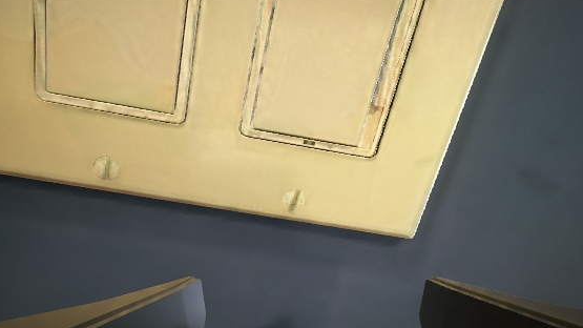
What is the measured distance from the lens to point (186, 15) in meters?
0.117

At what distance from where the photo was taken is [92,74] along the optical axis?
0.121 m

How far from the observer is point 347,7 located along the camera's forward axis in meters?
0.115

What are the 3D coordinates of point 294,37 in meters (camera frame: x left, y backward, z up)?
(-0.001, -0.118, 0.027)

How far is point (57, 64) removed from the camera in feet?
0.394

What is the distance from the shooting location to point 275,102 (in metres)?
0.125

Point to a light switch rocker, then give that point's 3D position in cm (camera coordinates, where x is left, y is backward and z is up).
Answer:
[357, 13], at (-1.4, -11.6, 3.1)

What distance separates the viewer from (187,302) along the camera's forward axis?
3.86 inches

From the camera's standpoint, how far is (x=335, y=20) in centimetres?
11.6

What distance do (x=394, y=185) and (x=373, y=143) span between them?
0.045ft

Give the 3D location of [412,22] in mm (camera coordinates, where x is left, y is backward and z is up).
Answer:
(-26, -118, 30)

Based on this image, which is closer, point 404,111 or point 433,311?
point 433,311

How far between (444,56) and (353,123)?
0.082 ft

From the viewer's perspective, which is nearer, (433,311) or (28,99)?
(433,311)

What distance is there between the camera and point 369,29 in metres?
0.117

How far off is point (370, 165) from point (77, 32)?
0.072m
